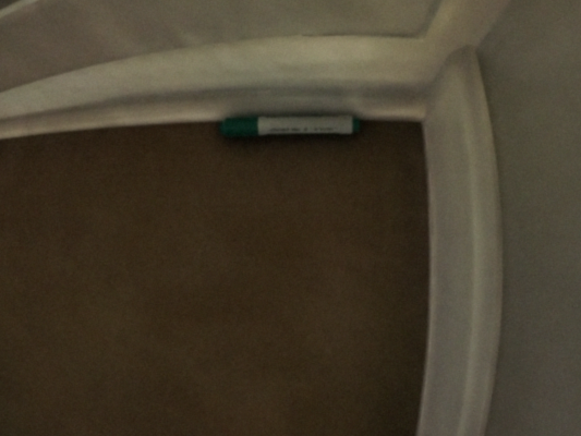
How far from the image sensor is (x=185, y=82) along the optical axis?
0.264 metres

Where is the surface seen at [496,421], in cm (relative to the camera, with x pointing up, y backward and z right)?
(-13.7, -16.6, 13.5)

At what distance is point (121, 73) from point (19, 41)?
9.6 cm

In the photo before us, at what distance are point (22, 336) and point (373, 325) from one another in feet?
1.267

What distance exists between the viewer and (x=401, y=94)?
277mm

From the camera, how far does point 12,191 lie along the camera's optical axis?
1.005 feet

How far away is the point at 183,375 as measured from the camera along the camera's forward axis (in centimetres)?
28.1

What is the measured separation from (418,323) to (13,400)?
48.5 cm

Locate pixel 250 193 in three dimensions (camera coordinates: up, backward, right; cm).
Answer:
(2.1, -29.3, -3.5)

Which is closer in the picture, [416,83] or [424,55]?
[424,55]

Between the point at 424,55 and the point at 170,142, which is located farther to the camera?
the point at 170,142

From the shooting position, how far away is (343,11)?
17.6 cm

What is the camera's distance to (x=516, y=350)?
0.162 metres

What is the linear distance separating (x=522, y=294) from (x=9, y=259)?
19.17 inches

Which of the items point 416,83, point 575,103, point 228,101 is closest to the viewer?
point 575,103

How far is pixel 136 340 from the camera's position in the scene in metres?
0.285

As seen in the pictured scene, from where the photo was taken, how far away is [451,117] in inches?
8.79

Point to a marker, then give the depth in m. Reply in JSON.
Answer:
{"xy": [239, 125], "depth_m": 0.280}
